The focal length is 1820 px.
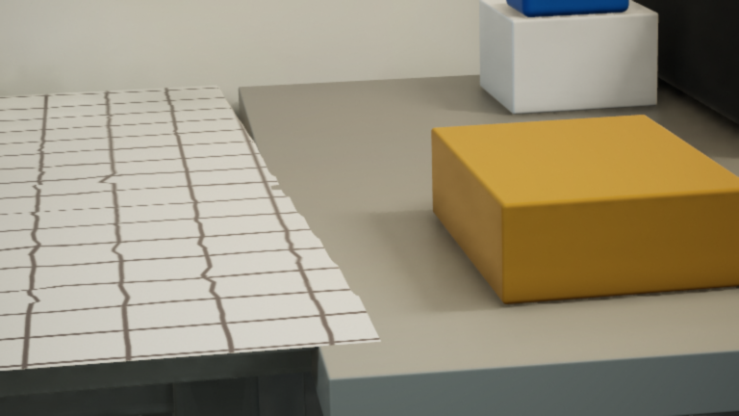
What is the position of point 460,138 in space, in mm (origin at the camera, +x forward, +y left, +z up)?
(1030, -52, 40)

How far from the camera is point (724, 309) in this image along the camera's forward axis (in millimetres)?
889

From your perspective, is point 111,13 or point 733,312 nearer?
point 733,312

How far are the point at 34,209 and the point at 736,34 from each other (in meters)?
0.483

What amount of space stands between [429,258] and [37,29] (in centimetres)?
56.3

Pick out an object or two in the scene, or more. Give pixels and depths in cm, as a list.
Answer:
- white box (627, 39): 132.8 cm
- orange box (682, 229): 90.7 cm

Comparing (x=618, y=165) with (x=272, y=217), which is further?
(x=272, y=217)

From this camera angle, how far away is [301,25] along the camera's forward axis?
1.474 meters

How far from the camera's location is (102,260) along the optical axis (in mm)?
998

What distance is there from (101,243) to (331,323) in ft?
0.661

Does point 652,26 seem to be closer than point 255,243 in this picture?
No

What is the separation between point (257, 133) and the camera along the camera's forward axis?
4.251ft

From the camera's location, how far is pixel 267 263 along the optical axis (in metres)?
0.985

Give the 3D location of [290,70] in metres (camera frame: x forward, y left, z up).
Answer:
(1.481, 0.065, 0.112)

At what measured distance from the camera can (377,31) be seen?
1.487 m

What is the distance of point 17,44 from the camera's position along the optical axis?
1.435m

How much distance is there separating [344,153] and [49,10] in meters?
0.334

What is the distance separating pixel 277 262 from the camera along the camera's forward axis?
3.235ft
